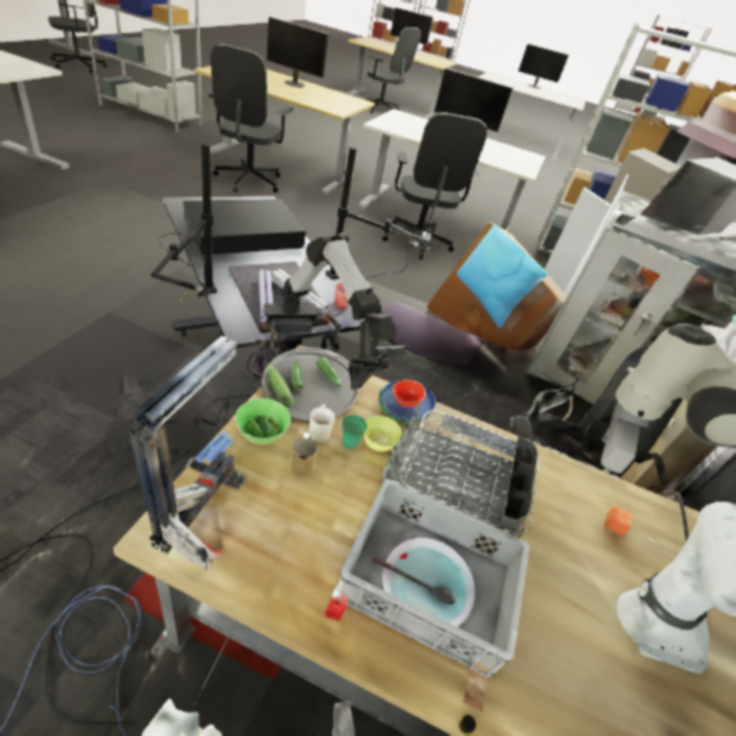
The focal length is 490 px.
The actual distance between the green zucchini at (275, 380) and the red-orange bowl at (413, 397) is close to 0.47 m.
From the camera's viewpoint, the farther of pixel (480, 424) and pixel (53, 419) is pixel (53, 419).
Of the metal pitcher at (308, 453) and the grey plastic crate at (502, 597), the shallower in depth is the grey plastic crate.
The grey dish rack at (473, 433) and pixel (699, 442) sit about 1.37 m from each other.
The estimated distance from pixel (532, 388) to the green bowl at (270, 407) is 2.08 m.
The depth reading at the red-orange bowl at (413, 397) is 1.68 m.
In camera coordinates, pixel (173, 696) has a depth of 1.58 m.
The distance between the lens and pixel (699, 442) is 2.22 m.
